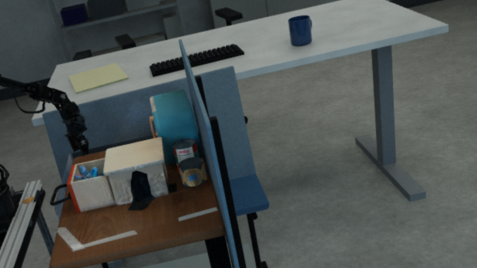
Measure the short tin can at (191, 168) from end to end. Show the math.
Physical size ≈ 7.9 cm
Edges: (189, 157), (196, 186)
Size in pixels = √((196 - 189)² + (186 - 157)²) = 30 px
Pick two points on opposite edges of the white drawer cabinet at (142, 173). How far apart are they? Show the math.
Physical size ≈ 15.1 cm
Edges: (110, 184), (165, 166)
Size in pixels = √((165 - 110)² + (184 - 166)²) = 58 px
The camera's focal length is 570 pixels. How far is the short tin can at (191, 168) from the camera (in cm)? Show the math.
Depth = focal length · physical size / size in pixels = 570 · 7.9 / 30 = 150.1 cm
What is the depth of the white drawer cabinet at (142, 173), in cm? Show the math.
Depth = focal length · physical size / size in pixels = 570 · 15.1 / 58 = 148.4 cm
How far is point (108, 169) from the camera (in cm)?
137.3
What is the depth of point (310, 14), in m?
2.520
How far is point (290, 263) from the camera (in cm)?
215.3
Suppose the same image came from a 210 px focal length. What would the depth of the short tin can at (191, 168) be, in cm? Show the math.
Depth = focal length · physical size / size in pixels = 210 · 7.9 / 30 = 55.3 cm
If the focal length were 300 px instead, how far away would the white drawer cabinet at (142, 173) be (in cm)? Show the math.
Depth = focal length · physical size / size in pixels = 300 · 15.1 / 58 = 78.1 cm
